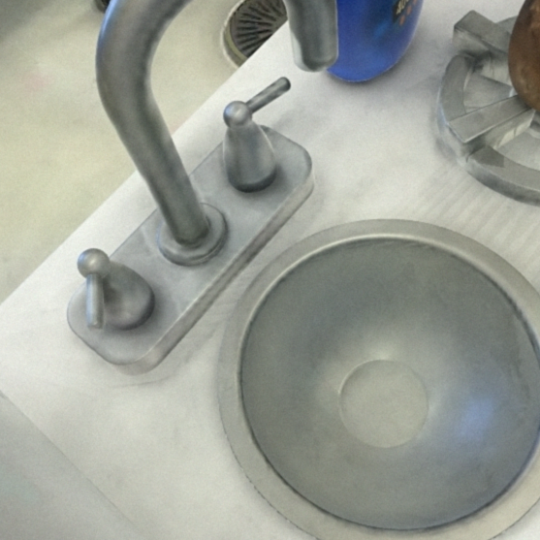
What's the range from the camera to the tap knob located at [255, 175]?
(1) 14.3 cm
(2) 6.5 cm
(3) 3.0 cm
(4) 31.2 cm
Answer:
4
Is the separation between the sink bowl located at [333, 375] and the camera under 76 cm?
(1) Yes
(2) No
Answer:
1
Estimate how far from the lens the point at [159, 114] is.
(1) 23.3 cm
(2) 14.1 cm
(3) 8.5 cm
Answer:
1
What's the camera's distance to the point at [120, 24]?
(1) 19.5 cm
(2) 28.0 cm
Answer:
1
